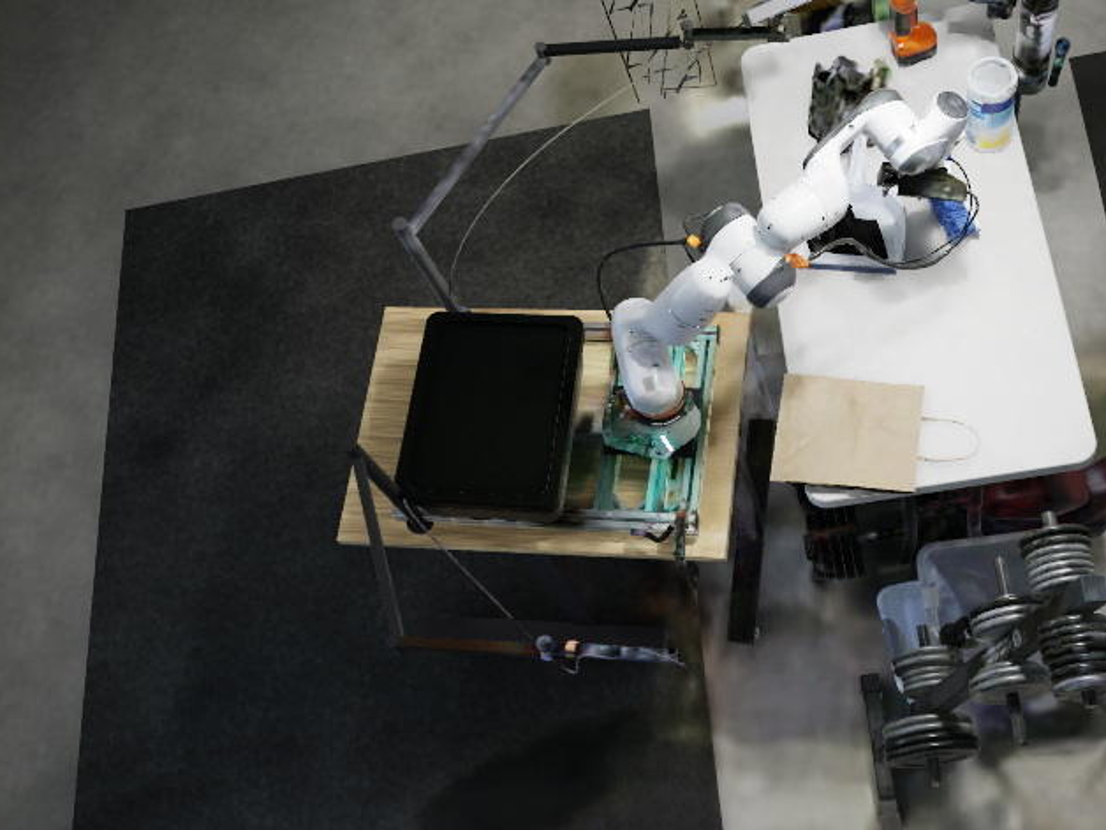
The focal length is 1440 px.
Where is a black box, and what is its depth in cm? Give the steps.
Location: (481, 464)
Edges: (475, 518), (504, 313)
Span in pixels = sqrt((504 - 475)**2 + (518 - 313)**2) = 207 px
Real span ~ 47.1 cm
Distance from the camera = focal length * real span / span in pixels = 1440 * 47.1 / 207 = 327.7 cm
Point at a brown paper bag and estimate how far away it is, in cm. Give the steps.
Location: (830, 425)
Edges: (776, 427), (919, 441)
Span in pixels = sqrt((919 - 776)**2 + (441 - 427)**2) = 144 px
Real span ~ 30.1 cm
Distance from the camera = focal length * real span / span in pixels = 1440 * 30.1 / 144 = 301.0 cm
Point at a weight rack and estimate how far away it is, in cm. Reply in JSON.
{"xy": [1073, 601], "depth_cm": 261.8}
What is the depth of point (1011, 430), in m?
3.015
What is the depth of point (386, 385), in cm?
349.1
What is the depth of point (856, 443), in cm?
305.0
